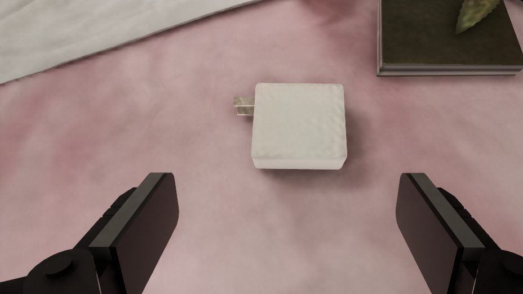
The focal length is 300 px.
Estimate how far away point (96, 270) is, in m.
0.070
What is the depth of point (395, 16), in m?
0.214
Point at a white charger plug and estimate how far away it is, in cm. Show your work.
Location: (304, 119)
Endpoints: (253, 125), (345, 126)
Apparent size = √((345 − 253)² + (126 − 125)²) = 92 px
Real size ≈ 5.1 cm
Distance = focal length × real size / apparent size = 300 × 5.1 / 92 = 16.6 cm
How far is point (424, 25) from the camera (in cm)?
21.1
